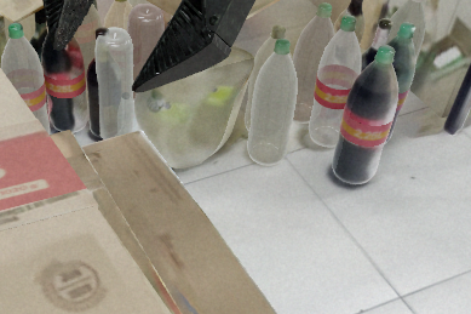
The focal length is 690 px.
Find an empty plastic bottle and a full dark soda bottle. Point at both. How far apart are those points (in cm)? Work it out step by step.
Empty plastic bottle: at (276, 85), depth ≈ 162.0 cm
Full dark soda bottle: at (372, 91), depth ≈ 154.2 cm
Offset in the image plane ≈ 20.2 cm
Depth offset = 162.0 - 154.2 = 7.8 cm
Total distance = sqrt(offset in the image plane^2 + depth offset^2) = sqrt(20.2^2 + 7.8^2) = 21.7 cm
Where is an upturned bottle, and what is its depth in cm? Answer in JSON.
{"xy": [121, 63], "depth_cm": 166.9}
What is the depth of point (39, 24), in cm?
178.1
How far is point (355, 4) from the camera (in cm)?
185.8
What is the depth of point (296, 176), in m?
1.788
